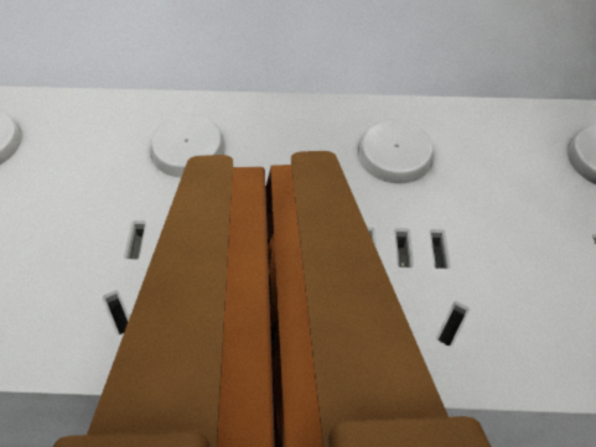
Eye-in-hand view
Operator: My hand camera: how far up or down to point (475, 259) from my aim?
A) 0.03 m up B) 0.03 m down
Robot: B)
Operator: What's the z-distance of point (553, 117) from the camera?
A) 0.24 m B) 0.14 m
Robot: B)
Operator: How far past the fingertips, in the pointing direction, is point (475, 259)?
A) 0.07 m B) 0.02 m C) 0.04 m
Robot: C)
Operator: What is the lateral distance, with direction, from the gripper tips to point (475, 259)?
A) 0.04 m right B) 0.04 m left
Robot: A)
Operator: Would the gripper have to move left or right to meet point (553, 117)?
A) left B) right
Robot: B)
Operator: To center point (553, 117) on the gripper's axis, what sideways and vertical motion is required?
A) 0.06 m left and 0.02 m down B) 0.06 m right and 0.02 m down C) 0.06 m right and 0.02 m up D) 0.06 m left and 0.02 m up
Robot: B)
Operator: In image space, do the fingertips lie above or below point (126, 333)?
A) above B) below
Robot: A)
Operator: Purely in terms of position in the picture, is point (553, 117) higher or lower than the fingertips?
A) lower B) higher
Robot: B)
